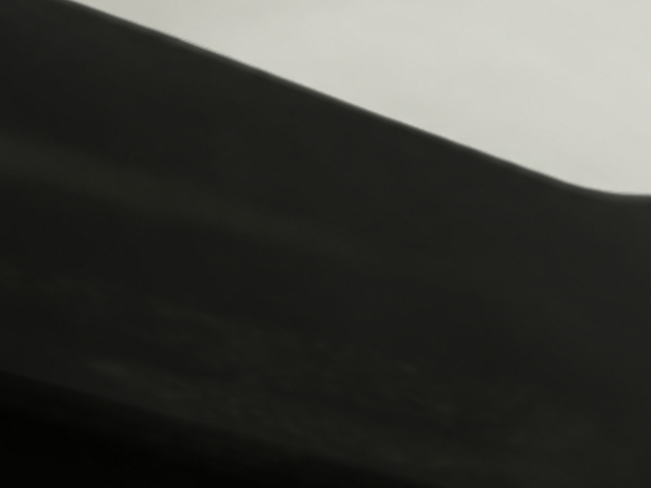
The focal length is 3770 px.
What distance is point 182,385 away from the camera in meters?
0.477

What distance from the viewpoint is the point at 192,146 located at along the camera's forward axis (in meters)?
0.531

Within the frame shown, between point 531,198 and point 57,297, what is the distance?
8.5cm

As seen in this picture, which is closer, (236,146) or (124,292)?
(124,292)

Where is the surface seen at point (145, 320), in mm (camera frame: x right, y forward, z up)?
(-23, 488, -10)

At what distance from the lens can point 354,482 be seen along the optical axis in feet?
1.537

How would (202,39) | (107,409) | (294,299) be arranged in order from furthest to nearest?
(202,39), (294,299), (107,409)

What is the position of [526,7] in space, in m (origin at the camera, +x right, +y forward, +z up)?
(0.037, 0.702, 0.044)

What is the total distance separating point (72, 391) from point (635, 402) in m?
0.079

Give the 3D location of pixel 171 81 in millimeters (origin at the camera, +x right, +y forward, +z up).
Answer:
(-22, 546, 24)

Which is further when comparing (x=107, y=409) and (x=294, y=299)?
(x=294, y=299)

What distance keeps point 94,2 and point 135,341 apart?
0.187 meters

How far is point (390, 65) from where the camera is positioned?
0.667m

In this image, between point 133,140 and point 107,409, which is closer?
point 107,409

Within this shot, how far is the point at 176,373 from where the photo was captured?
18.86 inches

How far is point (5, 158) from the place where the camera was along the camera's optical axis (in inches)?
20.29

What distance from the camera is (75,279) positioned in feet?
1.617

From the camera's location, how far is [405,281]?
513 mm

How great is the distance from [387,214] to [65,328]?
0.064 metres

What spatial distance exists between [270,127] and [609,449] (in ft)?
0.269

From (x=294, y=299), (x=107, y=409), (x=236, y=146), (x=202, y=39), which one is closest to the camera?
(x=107, y=409)

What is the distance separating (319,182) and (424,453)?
0.066m

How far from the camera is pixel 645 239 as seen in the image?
54.0 centimetres
